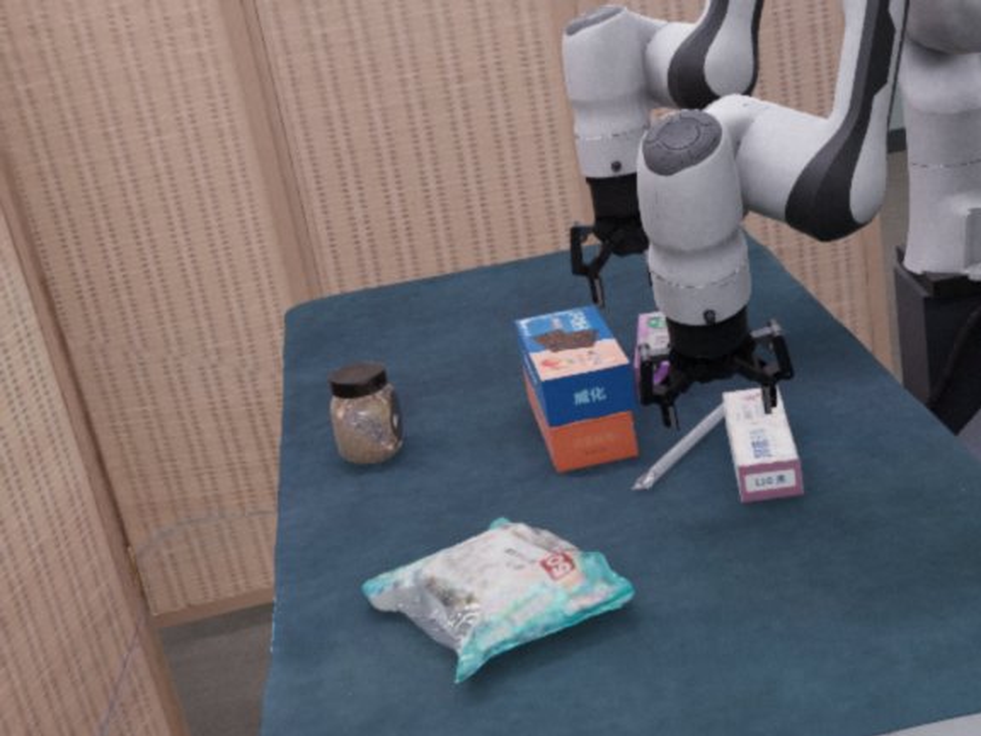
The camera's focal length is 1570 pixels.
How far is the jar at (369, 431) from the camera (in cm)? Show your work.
Real size ~ 7.6 cm
Endpoints: (361, 397), (377, 461)
Size in pixels = sqrt((377 - 361)**2 + (461 - 397)**2) = 66 px
Depth = focal length * real size / size in pixels = 1570 * 7.6 / 66 = 180.8 cm
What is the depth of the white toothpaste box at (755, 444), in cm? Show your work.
Real size ~ 6.3 cm
Endpoints: (730, 449), (791, 437)
Size in pixels = sqrt((791 - 730)**2 + (449 - 437)**2) = 62 px
Depth = focal length * real size / size in pixels = 1570 * 6.3 / 62 = 159.5 cm
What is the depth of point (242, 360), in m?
2.879
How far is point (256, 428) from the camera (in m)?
2.928
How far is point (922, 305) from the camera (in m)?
2.015
